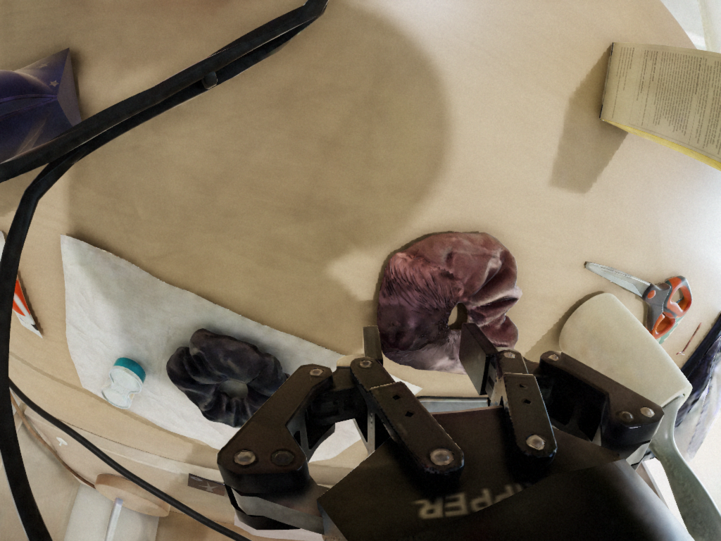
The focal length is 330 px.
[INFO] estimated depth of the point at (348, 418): 117 mm
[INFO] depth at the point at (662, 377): 138 mm
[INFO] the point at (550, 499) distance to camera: 35 mm
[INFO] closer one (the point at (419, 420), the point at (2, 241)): the point at (419, 420)
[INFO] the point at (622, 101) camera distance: 124 mm
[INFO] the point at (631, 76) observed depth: 113 mm
